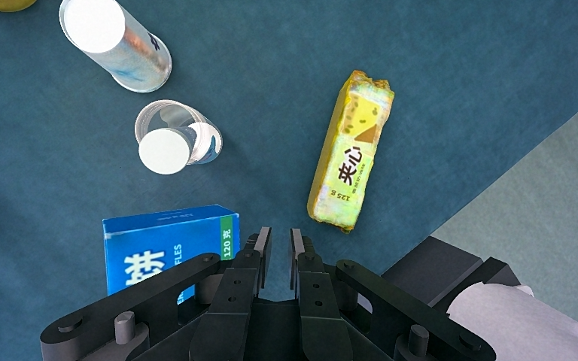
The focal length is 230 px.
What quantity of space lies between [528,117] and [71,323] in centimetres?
55.8

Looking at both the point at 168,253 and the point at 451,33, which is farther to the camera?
the point at 451,33

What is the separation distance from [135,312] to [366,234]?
322 mm

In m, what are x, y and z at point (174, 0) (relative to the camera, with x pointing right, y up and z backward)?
(-0.143, 0.226, -0.284)

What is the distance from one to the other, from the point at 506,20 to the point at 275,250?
1.616 ft

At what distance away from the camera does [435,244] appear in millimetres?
463

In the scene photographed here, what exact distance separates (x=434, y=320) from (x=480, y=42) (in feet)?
1.448

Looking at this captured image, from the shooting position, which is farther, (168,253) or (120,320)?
(168,253)

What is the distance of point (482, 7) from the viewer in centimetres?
33.8

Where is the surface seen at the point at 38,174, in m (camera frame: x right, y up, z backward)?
(-0.312, 0.007, -0.281)

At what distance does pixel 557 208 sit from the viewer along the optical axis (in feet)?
4.247

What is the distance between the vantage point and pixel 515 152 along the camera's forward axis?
0.367 metres

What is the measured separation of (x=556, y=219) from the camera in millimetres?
1301

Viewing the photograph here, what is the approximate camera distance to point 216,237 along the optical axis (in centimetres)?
19.3

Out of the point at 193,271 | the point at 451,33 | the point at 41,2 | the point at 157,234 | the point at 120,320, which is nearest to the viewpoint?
the point at 120,320

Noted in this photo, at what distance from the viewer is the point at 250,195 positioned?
318 millimetres

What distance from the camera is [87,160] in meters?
0.287
